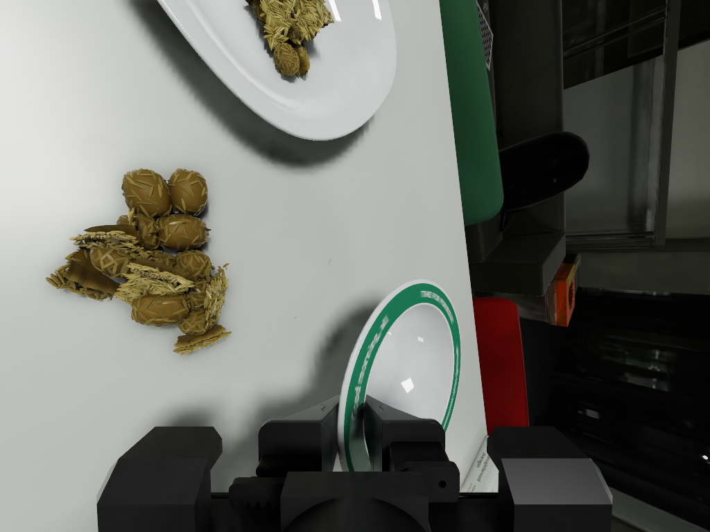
Operator: What is the distance between the camera and the surface at x=244, y=128?
Robot: Somewhere near 19.5 cm.
Operator: If I'm looking through this camera, how far away is the surface at x=478, y=163?
Robot: The depth is 52.8 cm.
Operator: Determine the distance from the surface at x=453, y=225 to the surface at x=378, y=242.
Robot: ~19.1 cm
Operator: Would you say the surface at x=453, y=225 lies more than 30 cm from where the camera is?
Robot: yep
Operator: Tell me the distance from the camera to the surface at x=51, y=432.
Robot: 13.2 cm.
Operator: Is the camera closer to the surface at x=460, y=24 than to the surface at x=16, y=75?
Robot: nope
Operator: The surface at x=378, y=242 is how far from the camera?
Robot: Looks like 30.4 cm.
Operator: Say how far the surface at x=244, y=128 is from the surface at x=460, y=24.
Robot: Close to 46.1 cm.
